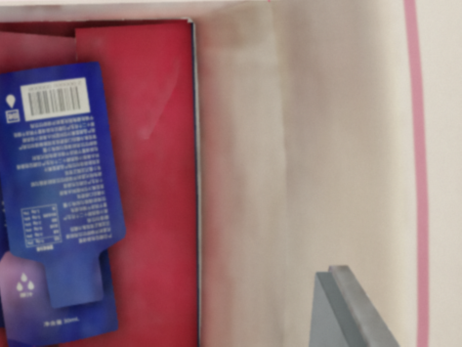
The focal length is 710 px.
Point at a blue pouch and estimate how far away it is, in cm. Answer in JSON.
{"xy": [60, 220], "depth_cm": 39.5}
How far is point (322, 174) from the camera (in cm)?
28.0
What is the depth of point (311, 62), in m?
0.28
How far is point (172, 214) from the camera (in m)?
0.44
